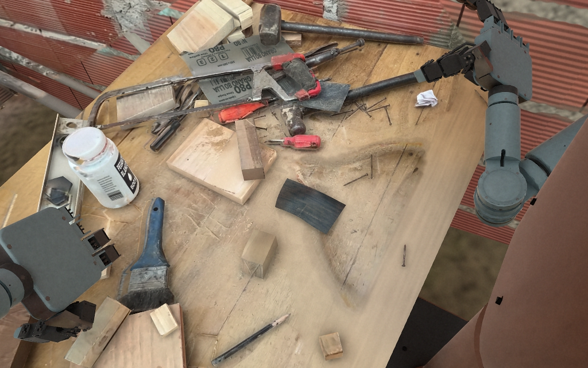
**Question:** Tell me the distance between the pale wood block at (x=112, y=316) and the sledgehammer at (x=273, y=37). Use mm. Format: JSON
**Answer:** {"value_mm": 643}

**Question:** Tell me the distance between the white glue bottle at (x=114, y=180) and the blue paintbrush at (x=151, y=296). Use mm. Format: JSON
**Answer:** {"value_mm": 203}

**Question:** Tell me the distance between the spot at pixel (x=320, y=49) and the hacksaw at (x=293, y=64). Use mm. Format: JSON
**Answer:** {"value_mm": 105}

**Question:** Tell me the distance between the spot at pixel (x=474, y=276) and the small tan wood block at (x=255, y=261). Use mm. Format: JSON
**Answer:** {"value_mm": 1034}

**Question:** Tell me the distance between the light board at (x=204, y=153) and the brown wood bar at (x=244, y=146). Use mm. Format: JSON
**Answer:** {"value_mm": 91}

